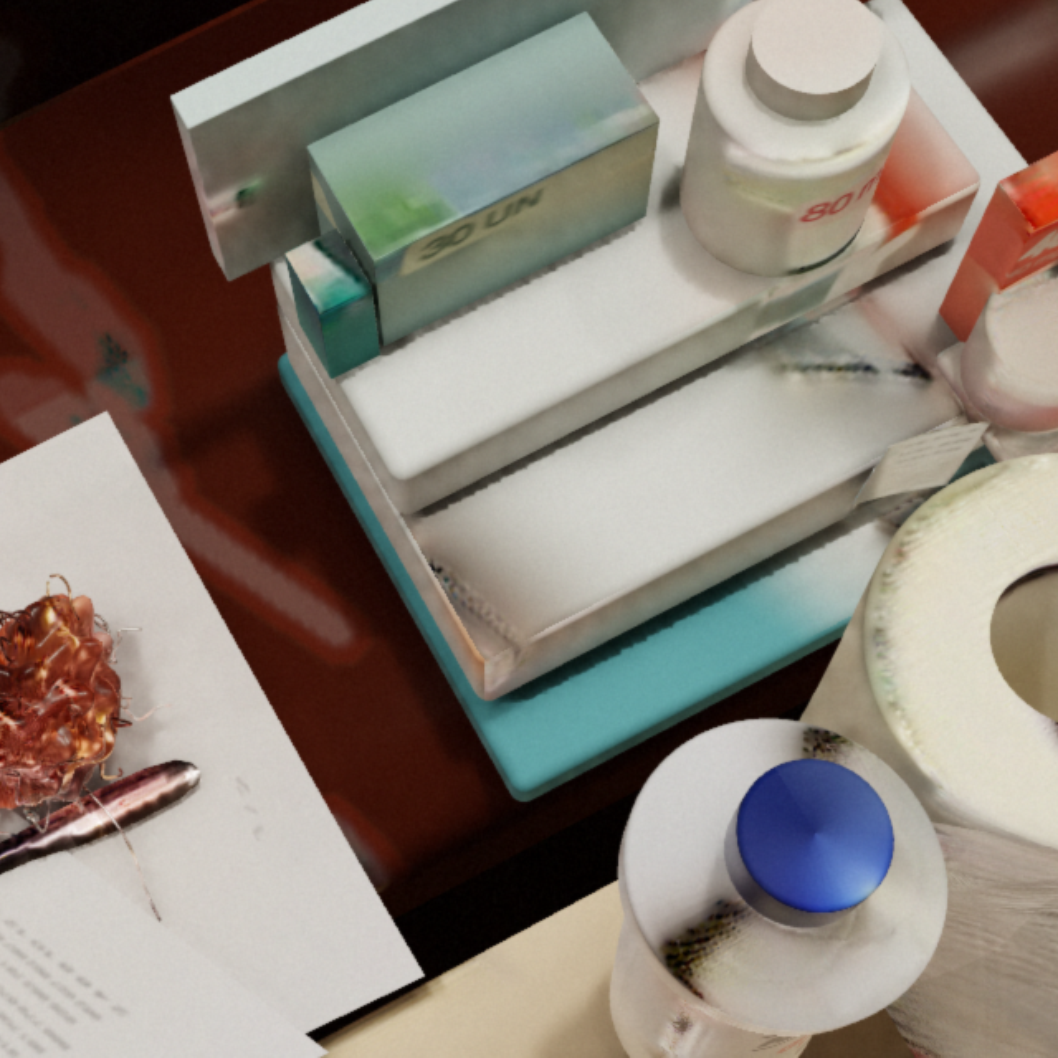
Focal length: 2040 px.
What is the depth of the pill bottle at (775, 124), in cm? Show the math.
True span ≈ 5.6 cm
Edges: (696, 95), (884, 166)
Apparent span = sqrt((884 - 696)^2 + (166 - 95)^2) = 201 px
Depth = focal length * true span / apparent span = 2040 * 5.6 / 201 = 56.8 cm
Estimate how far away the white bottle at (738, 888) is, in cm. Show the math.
True span ≈ 7.3 cm
Edges: (618, 888), (947, 888)
Apparent span = 947 - 618 = 329 px
Depth = focal length * true span / apparent span = 2040 * 7.3 / 329 = 45.3 cm
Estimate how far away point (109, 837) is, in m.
0.683
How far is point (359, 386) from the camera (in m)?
0.615
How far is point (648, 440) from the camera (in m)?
0.639
